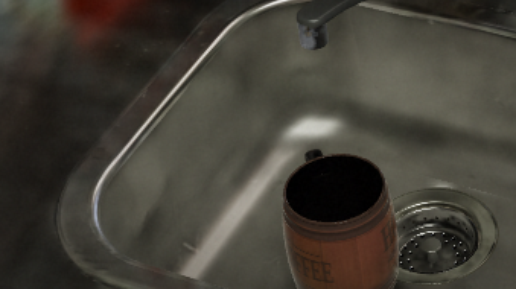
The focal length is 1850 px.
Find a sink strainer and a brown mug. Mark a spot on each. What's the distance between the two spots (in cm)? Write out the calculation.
Sink strainer: pixel (422, 236), depth ≈ 166.7 cm
Brown mug: pixel (329, 248), depth ≈ 150.8 cm
Offset across the image ≈ 7.4 cm
Depth offset = 166.7 - 150.8 = 15.9 cm
Straight-line distance = sqrt(offset across the image^2 + depth offset^2) = sqrt(7.4^2 + 15.9^2) = 17.5 cm
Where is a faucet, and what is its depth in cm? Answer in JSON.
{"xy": [311, 40], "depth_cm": 143.2}
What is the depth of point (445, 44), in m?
1.647
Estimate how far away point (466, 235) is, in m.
1.654
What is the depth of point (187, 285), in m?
1.399
